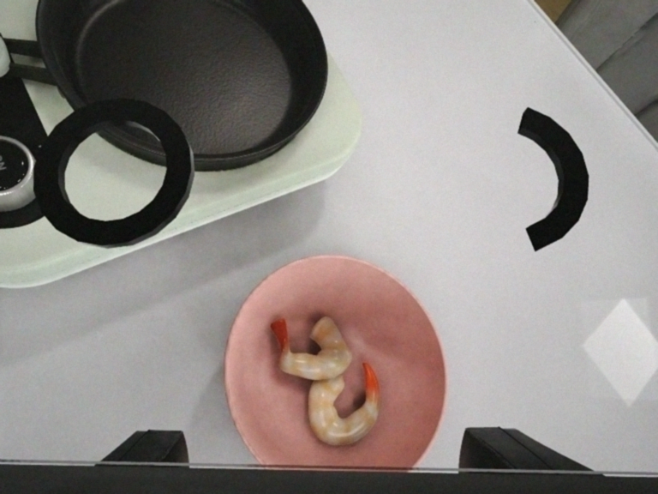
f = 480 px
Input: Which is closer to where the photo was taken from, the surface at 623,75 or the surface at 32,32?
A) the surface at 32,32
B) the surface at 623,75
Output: A
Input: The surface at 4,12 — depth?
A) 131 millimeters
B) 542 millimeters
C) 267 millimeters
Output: C
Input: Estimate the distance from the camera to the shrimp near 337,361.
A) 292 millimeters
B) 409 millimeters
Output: A
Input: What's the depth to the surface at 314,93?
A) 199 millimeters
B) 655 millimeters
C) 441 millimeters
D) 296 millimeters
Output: D
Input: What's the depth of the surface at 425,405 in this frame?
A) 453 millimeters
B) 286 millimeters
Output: B
